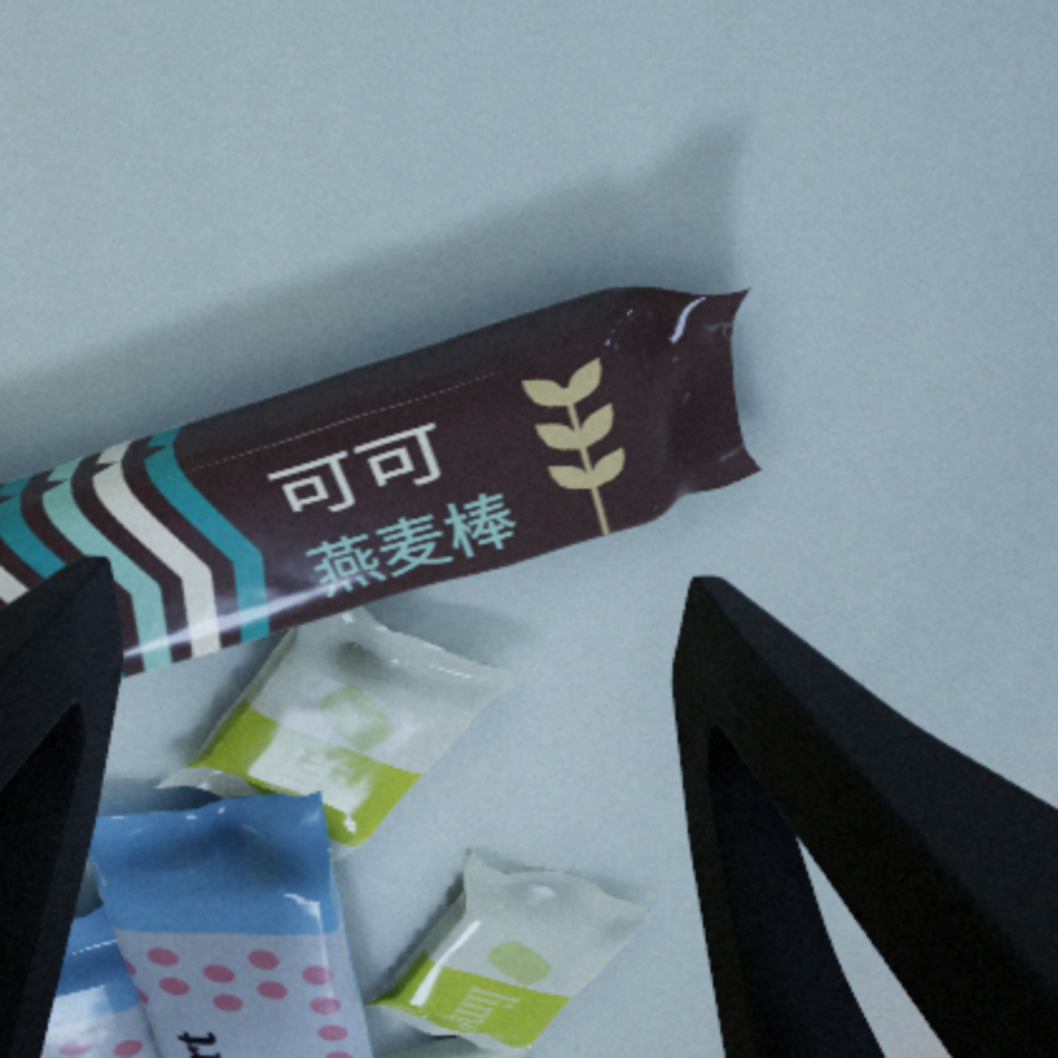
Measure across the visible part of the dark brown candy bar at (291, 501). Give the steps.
Real size: about 3.4 cm
Edges: (259, 398), (327, 616)
Apparent size = sqrt((327 - 259)^2 + (616 - 398)^2) = 228 px
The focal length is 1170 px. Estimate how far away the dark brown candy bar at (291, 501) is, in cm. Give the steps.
Depth = focal length * real size / apparent size = 1170 * 3.4 / 228 = 17.4 cm
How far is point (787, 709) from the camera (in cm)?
8.6
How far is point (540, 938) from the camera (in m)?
0.234
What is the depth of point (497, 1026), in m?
0.251
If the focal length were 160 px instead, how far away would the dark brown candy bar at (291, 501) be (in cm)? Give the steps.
Depth = focal length * real size / apparent size = 160 * 3.4 / 228 = 2.4 cm
